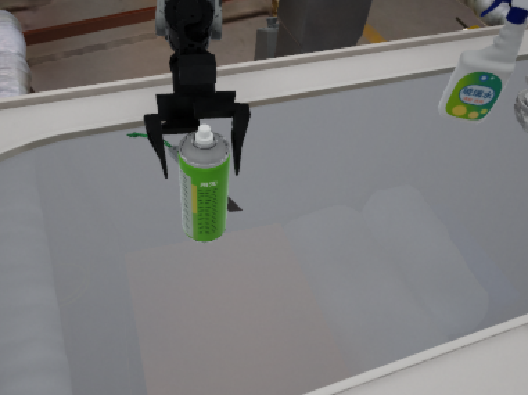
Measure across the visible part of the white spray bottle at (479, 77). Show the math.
Real size ≈ 18.8 cm
Endpoints: (460, 121), (506, 19)
Size in the image = √((506 - 460)² + (121 - 19)²) = 112 px
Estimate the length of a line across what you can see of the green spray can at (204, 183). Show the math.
Real size ≈ 6.1 cm
Endpoints: (180, 183), (228, 183)
Size in the image = 228 - 180 = 48 px
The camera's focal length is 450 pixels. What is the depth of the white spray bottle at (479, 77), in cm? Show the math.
Depth = focal length × real size / size in the image = 450 × 18.8 / 112 = 75.5 cm
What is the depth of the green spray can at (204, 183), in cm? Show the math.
Depth = focal length × real size / size in the image = 450 × 6.1 / 48 = 57.2 cm
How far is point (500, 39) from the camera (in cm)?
74.4
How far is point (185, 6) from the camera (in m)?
0.59
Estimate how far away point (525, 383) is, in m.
0.55
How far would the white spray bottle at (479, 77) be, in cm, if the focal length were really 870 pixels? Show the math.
Depth = focal length × real size / size in the image = 870 × 18.8 / 112 = 146.0 cm
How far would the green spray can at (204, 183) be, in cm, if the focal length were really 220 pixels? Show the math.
Depth = focal length × real size / size in the image = 220 × 6.1 / 48 = 28.0 cm
